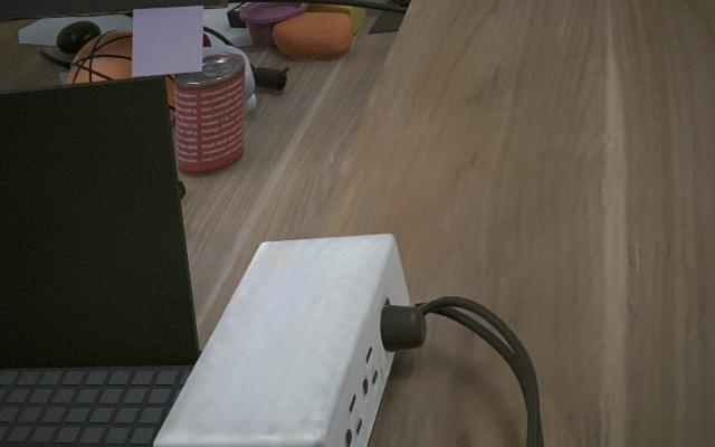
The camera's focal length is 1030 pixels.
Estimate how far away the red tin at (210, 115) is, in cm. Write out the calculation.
Actual size ≈ 11.7 cm
Opposite edges: (210, 55), (210, 176)
Size in the image = 176 − 55 = 121 px
Distance from the camera = focal length × actual size / size in the image = 1030 × 11.7 / 121 = 99.6 cm
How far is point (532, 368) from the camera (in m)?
0.42
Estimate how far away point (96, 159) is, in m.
0.69
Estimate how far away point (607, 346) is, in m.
0.47
